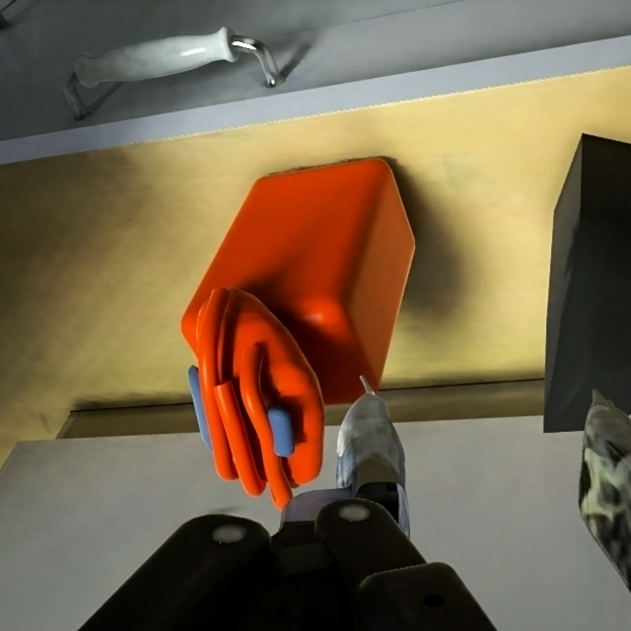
Input: how far to strafe and how far to raise or lower to aim at the spot at pixel (83, 585)
(1) left 0.160 m, then up 0.171 m
(2) right 0.160 m, then up 0.171 m
(3) left 0.160 m, then down 0.171 m
(4) right 0.160 m, then down 0.171 m
Output: (3)
Input: Please identify which of the spot at pixel (367, 31) and the spot at pixel (243, 249) is closest to the gripper fingertips.
(1) the spot at pixel (367, 31)
(2) the spot at pixel (243, 249)
Output: (2)
Input: What's the approach distance from the fingertips to the spot at pixel (83, 585)?
(1) 0.922 m
(2) 0.423 m
(3) 0.194 m
(4) 2.012 m
Output: (3)
